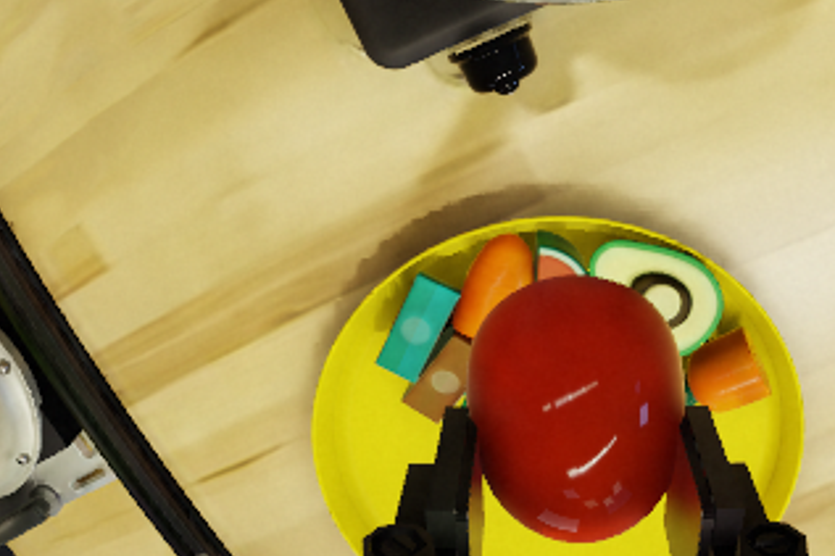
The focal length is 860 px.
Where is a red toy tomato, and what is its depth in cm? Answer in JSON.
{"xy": [578, 375], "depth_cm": 15.6}
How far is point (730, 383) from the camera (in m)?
0.390
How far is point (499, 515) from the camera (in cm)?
46.5
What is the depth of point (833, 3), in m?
0.351
